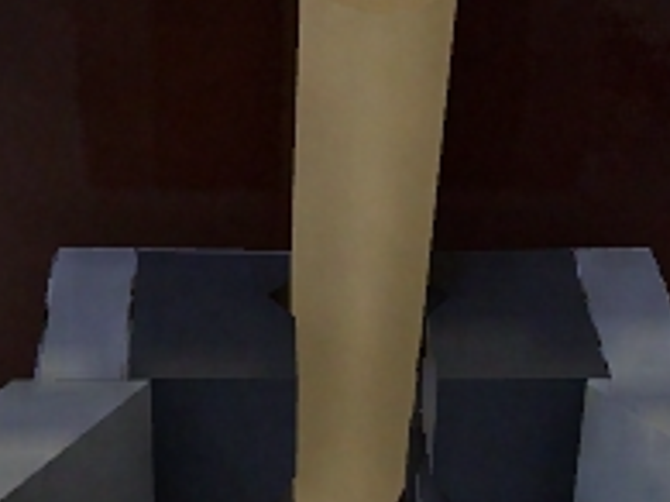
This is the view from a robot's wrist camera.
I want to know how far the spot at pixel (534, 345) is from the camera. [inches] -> about 4.5 inches
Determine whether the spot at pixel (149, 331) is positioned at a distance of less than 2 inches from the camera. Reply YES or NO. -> NO
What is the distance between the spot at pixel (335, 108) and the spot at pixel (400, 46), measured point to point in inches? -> about 0.2 inches
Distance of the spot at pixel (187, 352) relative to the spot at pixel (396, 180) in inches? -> about 0.6 inches
